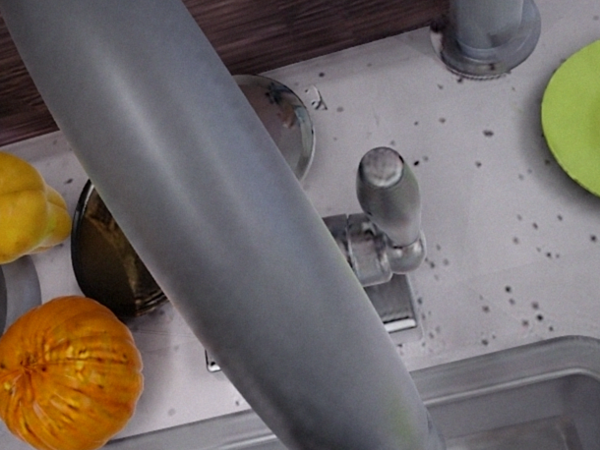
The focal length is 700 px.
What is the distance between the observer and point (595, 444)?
295mm

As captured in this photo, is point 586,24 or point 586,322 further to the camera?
point 586,24

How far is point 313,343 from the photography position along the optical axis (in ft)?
0.251

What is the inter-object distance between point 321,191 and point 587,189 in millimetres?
115

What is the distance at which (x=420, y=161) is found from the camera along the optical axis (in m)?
0.322

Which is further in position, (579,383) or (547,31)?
(547,31)

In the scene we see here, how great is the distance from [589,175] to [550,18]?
0.300 ft

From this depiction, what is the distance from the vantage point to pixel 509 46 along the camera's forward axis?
32.8 cm

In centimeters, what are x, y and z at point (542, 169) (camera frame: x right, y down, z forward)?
(10.7, -2.4, 30.8)

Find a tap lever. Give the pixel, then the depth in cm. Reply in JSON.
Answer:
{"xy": [393, 204], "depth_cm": 22.1}

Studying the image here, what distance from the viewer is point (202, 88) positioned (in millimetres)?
74

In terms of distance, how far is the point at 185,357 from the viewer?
0.308 metres

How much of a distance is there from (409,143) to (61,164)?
0.181 metres

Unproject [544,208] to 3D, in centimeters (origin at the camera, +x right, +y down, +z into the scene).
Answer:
(10.5, -0.7, 30.1)

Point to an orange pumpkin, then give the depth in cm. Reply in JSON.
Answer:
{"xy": [78, 348], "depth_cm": 26.6}

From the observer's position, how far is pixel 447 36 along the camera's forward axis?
338 millimetres

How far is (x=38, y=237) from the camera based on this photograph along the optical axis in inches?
11.66

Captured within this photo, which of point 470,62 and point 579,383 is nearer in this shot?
point 579,383

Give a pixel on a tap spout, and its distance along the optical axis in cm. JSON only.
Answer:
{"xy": [302, 346], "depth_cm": 7.6}
